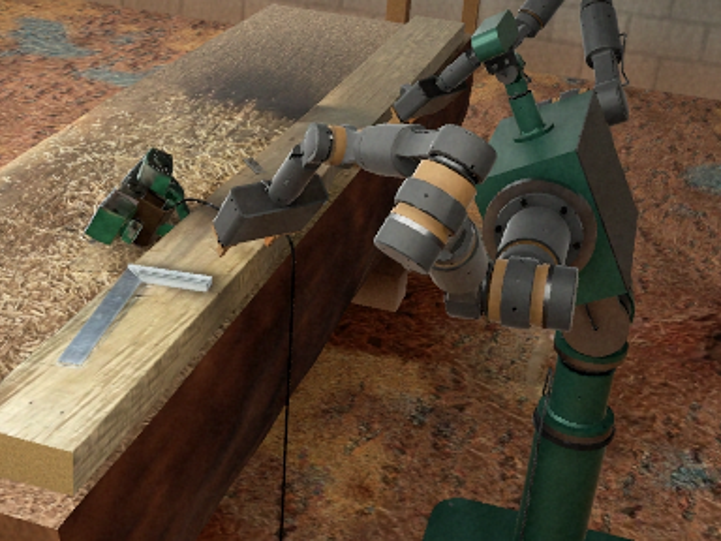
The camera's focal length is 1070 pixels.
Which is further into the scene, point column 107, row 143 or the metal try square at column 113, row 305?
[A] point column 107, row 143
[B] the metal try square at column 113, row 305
A
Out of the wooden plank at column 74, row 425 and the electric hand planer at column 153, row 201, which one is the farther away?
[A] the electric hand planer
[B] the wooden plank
A
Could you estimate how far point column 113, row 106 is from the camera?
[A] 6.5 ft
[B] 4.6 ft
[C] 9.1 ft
C
